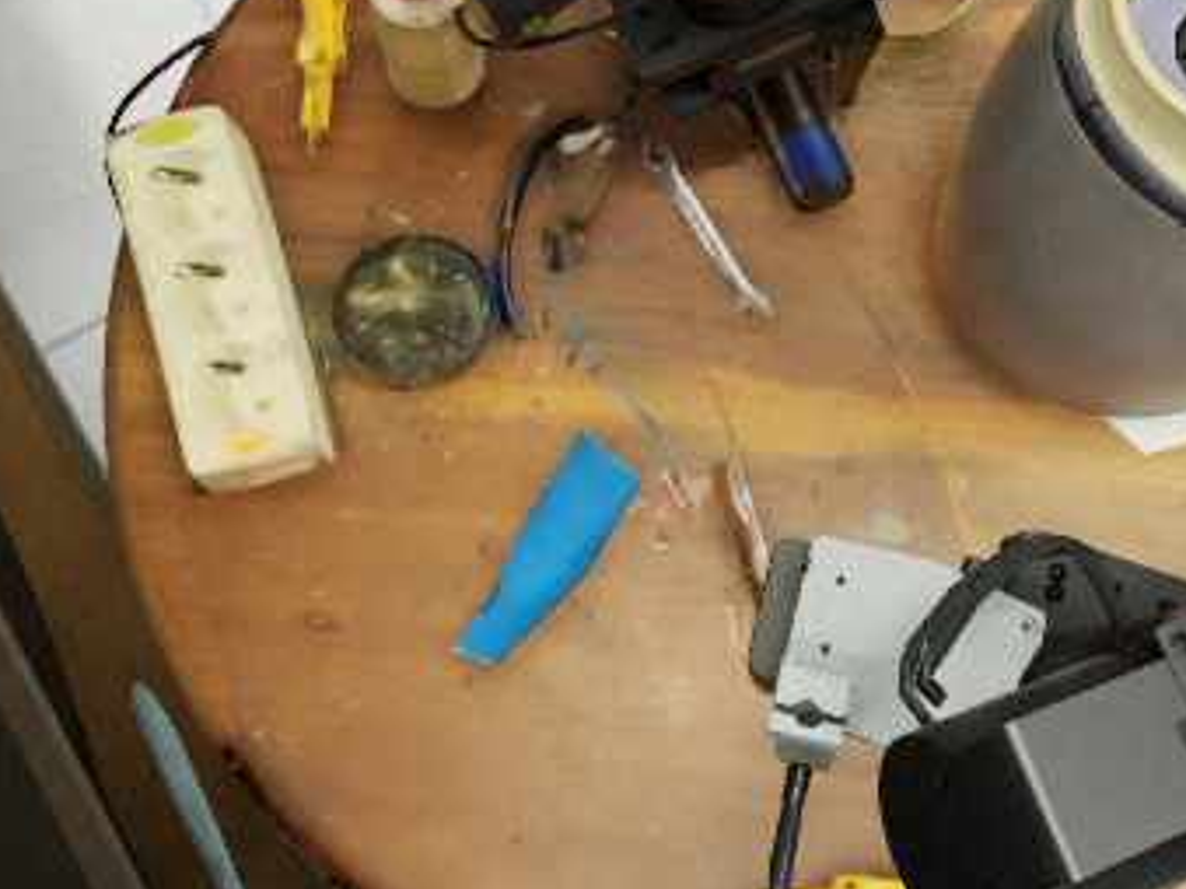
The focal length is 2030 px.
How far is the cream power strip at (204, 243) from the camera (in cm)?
86.6
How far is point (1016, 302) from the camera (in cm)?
78.6
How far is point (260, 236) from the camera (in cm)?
83.5
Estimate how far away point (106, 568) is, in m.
1.18
